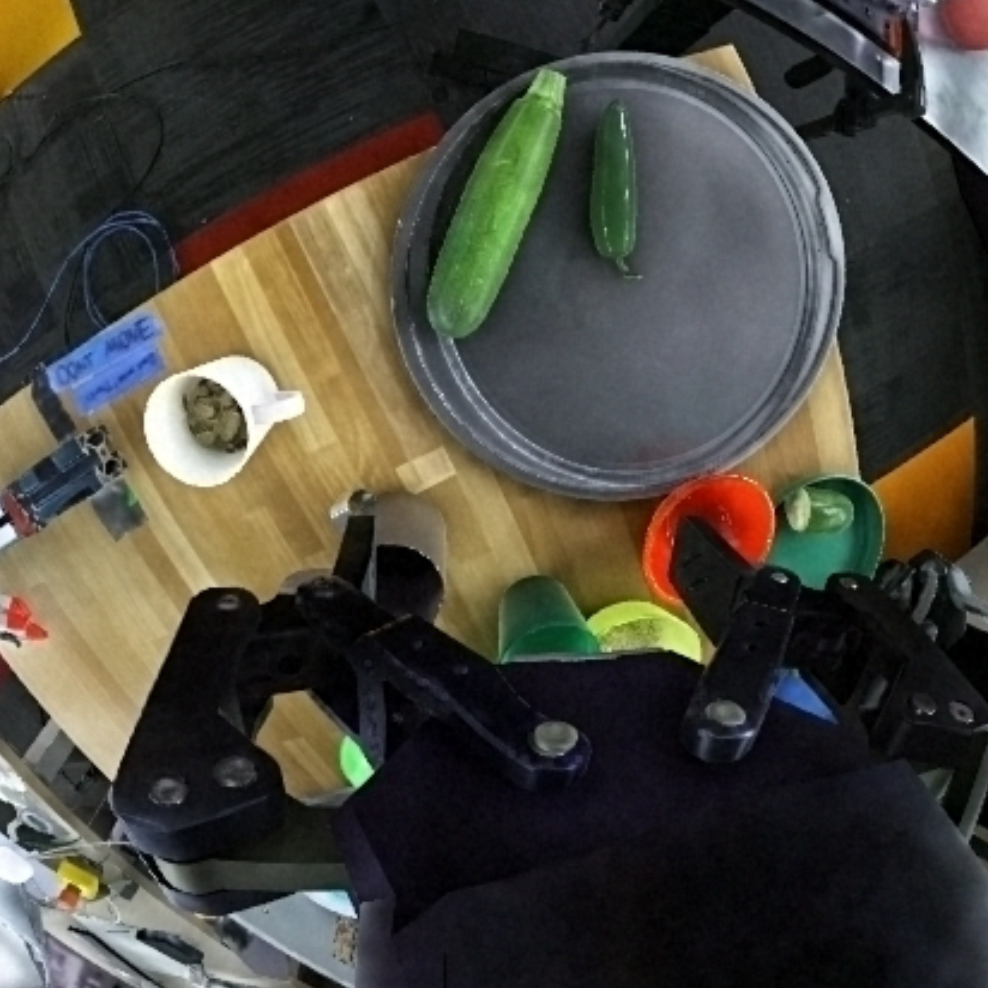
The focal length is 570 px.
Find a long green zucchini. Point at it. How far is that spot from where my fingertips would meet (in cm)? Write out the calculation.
Where the fingertips would meet: at (525, 527), depth ≈ 16.7 cm
Long green zucchini: at (488, 245), depth ≈ 33.4 cm
Ahead = object depth - fingertip depth = 33.4 - 16.7 = 16.7 cm
Right of the fingertips ≈ 0.8 cm
Down from the fingertips ≈ -14.0 cm
Distance = sqrt(ahead^2 + right^2 + down^2) = sqrt(16.7^2 + 0.8^2 + (-14.0)^2) = 21.8 cm
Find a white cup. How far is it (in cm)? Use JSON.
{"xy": [248, 380], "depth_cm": 35.5}
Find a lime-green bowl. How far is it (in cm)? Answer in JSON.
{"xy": [677, 634], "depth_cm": 44.4}
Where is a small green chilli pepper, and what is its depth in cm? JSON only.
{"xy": [607, 233], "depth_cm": 34.6}
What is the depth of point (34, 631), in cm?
47.9
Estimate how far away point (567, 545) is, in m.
0.44
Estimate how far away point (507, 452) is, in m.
0.41
